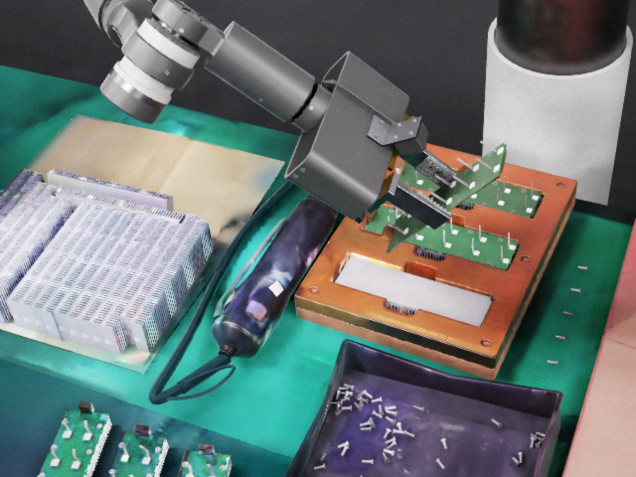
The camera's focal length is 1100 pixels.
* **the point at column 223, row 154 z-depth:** 139 centimeters
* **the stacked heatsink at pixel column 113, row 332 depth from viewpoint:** 114 centimeters
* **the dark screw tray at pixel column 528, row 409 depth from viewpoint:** 107 centimeters
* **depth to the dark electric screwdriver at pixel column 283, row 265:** 118 centimeters
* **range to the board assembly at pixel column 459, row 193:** 101 centimeters
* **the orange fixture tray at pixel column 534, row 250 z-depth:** 119 centimeters
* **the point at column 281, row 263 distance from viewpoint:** 118 centimeters
